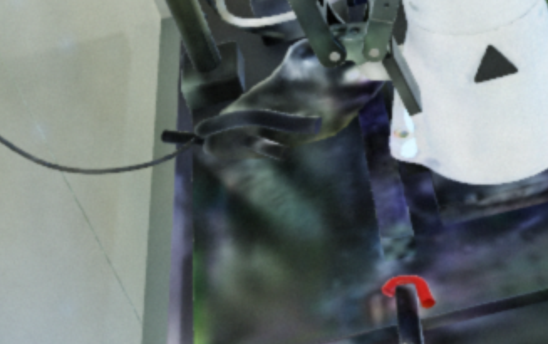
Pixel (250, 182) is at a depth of 107.3 cm.
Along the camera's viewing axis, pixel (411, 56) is 91.1 cm out.
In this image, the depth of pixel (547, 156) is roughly 91.2 cm.
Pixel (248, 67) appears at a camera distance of 120.9 cm.
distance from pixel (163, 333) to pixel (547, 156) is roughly 120.9 cm
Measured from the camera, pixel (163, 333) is 201.2 cm away.
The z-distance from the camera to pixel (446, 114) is 90.5 cm.
